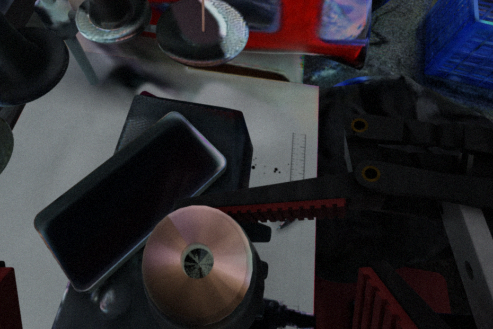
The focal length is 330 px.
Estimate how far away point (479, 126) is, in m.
0.11
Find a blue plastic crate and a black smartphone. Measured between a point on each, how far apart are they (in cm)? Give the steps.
Blue plastic crate: pixel (464, 62), depth: about 146.9 cm
Black smartphone: pixel (91, 228), depth: about 27.4 cm
Gap across the image: about 131.3 cm
Depth gap = 146.9 - 27.4 = 119.5 cm
Straight-line distance = sqrt(gap across the image^2 + depth gap^2) = sqrt(131.3^2 + 119.5^2) = 177.5 cm
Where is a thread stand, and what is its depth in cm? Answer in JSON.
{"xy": [202, 25], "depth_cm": 44.1}
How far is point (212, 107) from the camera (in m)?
0.35
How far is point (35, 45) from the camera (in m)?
0.45
